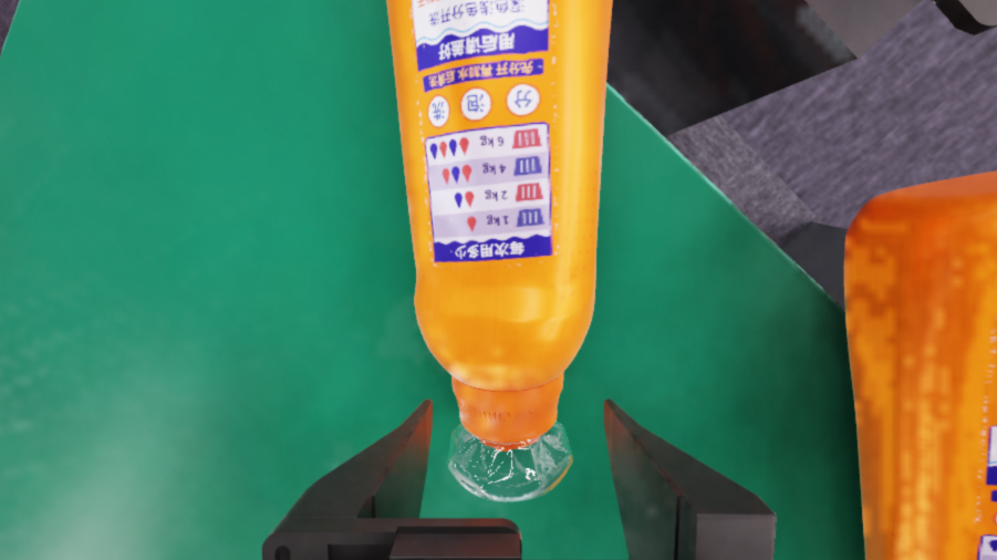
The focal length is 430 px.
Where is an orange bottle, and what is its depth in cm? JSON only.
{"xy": [465, 9], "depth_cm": 14.4}
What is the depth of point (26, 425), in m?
0.328
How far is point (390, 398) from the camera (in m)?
0.270
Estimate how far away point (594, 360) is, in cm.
24.2
